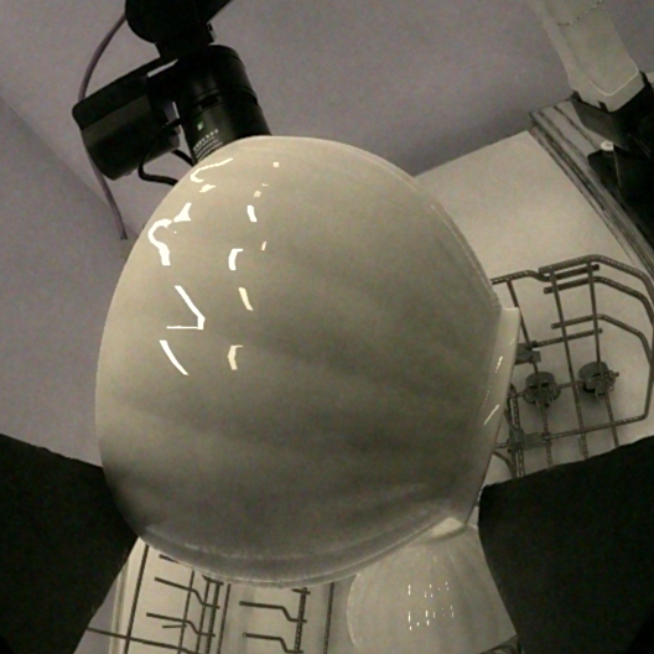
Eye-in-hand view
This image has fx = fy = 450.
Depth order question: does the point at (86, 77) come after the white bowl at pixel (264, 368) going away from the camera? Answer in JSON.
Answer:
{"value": true}
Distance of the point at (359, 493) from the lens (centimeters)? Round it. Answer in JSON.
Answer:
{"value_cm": 7}
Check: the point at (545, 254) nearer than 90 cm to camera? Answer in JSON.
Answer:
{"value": true}
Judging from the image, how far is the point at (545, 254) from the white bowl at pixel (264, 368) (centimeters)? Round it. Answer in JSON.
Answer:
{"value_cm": 49}
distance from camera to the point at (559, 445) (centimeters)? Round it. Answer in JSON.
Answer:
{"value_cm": 34}
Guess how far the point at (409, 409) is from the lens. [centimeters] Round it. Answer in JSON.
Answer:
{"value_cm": 7}
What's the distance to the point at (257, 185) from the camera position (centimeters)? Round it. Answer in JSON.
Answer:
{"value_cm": 8}
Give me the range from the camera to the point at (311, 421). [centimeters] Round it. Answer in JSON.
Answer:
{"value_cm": 6}
